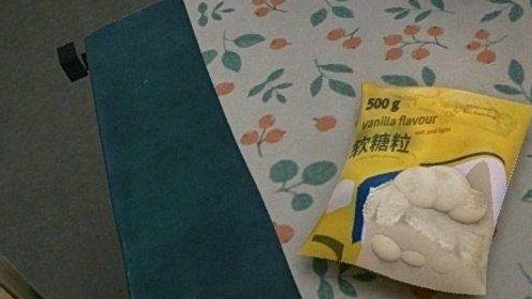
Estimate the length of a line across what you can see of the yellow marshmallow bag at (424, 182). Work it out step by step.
Physical span: about 15.6 cm
Endpoints: (345, 161), (501, 203)
Span in pixels = sqrt((501 - 345)^2 + (203 - 161)^2) = 162 px
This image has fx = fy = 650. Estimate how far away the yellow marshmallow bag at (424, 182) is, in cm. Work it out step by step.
Depth = focal length * physical span / span in pixels = 650 * 15.6 / 162 = 62.6 cm
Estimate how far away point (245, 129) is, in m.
0.788
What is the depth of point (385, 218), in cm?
59.0
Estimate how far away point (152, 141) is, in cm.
81.6
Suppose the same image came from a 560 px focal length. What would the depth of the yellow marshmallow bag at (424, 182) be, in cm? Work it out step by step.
Depth = focal length * physical span / span in pixels = 560 * 15.6 / 162 = 53.9 cm
